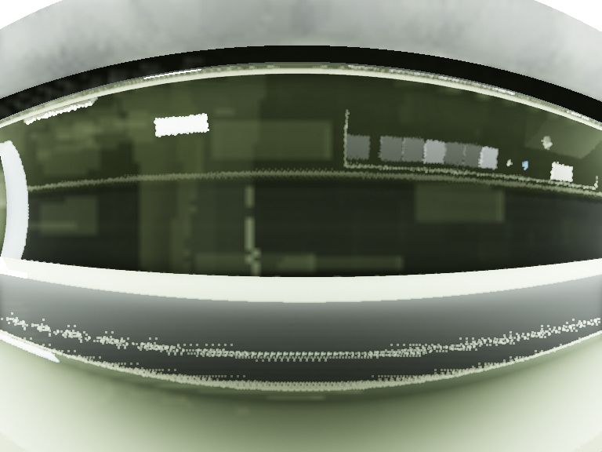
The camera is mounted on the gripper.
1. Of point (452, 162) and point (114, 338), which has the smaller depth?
Of point (452, 162) and point (114, 338), the lower depth value goes to point (114, 338).
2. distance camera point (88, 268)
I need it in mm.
Looking through the camera, point (88, 268) is about 70 millimeters away.
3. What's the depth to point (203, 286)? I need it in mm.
Looking through the camera, point (203, 286) is about 63 millimeters away.
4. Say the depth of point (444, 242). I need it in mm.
Seen from the camera, point (444, 242) lies at a depth of 76 millimeters.
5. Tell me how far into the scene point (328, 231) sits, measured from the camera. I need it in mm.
From the lens, point (328, 231) is about 76 millimeters away.
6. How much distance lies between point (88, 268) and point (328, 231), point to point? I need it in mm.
The vector from point (88, 268) to point (328, 231) has a length of 72 millimeters.
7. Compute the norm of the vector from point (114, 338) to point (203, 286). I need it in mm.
The 3D distance between point (114, 338) and point (203, 286) comes to 24 millimeters.
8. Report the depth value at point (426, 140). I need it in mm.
The estimated depth of point (426, 140) from the camera is 73 millimeters.
